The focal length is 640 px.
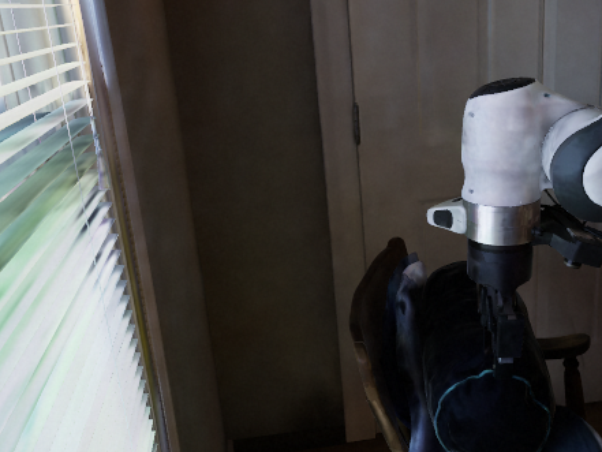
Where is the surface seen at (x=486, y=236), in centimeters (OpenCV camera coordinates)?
(21.0, 1.2, 72.7)

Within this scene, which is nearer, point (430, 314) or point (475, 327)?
point (475, 327)

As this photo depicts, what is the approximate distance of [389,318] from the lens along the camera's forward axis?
1052 mm

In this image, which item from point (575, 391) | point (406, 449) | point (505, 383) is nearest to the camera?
point (505, 383)

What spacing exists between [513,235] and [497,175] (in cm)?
7.2

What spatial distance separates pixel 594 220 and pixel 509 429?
32.6 centimetres

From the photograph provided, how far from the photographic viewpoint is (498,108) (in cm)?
67.9

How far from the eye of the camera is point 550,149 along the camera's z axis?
2.189ft

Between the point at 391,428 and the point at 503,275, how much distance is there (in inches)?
11.30

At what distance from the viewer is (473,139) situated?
2.312ft

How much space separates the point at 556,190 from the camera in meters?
0.635

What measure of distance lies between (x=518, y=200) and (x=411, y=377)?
389 mm

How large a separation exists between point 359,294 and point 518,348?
364 millimetres

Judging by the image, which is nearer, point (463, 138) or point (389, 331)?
point (463, 138)

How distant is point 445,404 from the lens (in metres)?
0.849

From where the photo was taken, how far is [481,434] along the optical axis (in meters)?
0.833

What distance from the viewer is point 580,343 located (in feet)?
4.088

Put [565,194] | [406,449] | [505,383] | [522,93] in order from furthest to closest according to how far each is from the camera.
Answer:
[406,449] → [505,383] → [522,93] → [565,194]

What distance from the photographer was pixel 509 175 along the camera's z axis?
0.698 metres

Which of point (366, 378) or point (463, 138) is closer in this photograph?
point (463, 138)

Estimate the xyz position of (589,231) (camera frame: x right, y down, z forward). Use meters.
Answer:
(0.325, 0.006, 0.727)

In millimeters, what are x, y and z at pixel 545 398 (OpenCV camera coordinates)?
(321, 226, 849)

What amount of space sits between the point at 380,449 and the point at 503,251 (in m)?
1.447
